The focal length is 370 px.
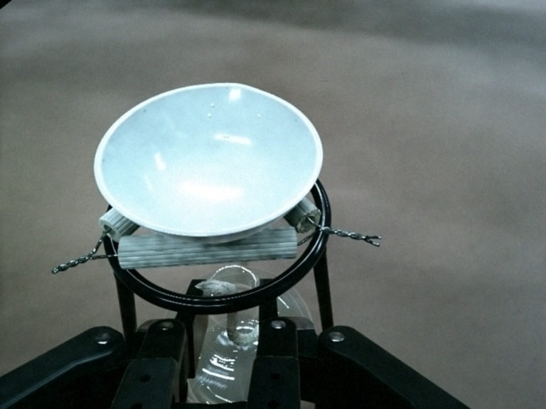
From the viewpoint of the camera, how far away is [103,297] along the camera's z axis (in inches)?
9.69

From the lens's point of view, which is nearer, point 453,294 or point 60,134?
point 453,294

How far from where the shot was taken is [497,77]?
0.473 m

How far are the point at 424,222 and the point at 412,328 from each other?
0.097 meters

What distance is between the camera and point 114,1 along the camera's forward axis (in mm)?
623

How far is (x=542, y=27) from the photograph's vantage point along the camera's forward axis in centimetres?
59.2

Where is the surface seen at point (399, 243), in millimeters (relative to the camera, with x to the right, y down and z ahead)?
(98, 31, 284)

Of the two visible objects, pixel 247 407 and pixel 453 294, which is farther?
pixel 453 294

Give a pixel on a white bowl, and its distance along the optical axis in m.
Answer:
(249, 146), 0.134 m

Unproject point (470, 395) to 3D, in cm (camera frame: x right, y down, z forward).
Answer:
(11.4, 11.0, 21.0)

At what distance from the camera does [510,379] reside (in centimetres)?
21.7

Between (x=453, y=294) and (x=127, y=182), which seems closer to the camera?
(x=127, y=182)

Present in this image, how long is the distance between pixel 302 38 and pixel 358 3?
7.36 inches

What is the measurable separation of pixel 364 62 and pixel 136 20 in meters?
0.358

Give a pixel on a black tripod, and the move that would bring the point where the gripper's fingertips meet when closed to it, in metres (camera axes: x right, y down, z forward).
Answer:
(151, 291), offset (-0.019, -0.017, -0.053)

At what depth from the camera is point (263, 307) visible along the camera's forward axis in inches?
5.25

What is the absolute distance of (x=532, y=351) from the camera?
0.229 metres

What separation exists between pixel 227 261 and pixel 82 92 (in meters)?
0.399

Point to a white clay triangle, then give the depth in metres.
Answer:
(133, 246), 0.110 metres

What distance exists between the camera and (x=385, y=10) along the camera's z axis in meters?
0.627
